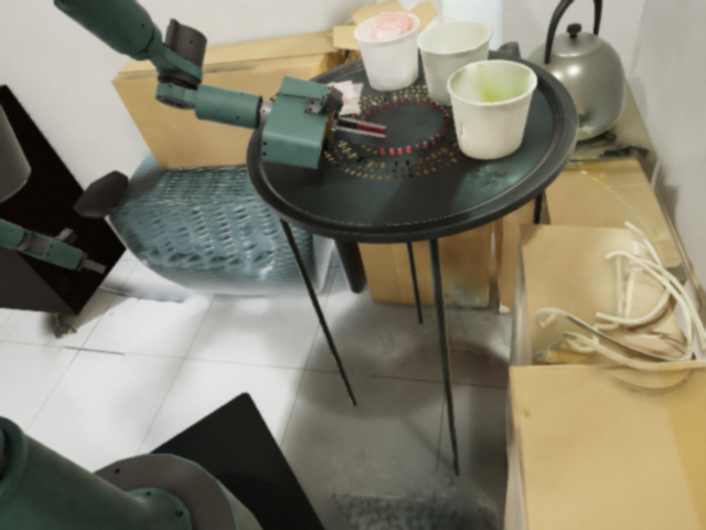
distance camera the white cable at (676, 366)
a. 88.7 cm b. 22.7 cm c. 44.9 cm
c
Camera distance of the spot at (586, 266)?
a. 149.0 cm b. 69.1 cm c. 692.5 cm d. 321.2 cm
b
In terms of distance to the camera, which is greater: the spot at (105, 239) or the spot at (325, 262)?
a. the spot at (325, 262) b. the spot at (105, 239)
b
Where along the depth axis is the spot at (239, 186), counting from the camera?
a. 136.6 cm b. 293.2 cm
a
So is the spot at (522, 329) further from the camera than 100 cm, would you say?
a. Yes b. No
b
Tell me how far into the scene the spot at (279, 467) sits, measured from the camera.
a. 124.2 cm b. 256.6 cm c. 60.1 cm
a
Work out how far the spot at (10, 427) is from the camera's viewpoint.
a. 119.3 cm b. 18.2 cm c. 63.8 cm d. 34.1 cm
c
